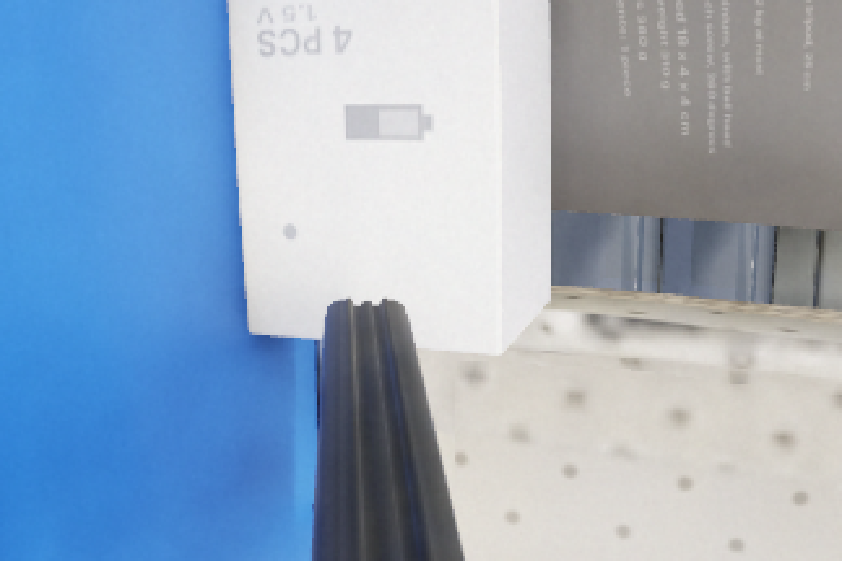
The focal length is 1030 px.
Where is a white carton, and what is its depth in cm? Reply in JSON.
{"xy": [341, 14], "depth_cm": 29.9}
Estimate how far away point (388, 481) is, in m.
0.167
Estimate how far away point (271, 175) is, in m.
0.328
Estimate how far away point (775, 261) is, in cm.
41.5
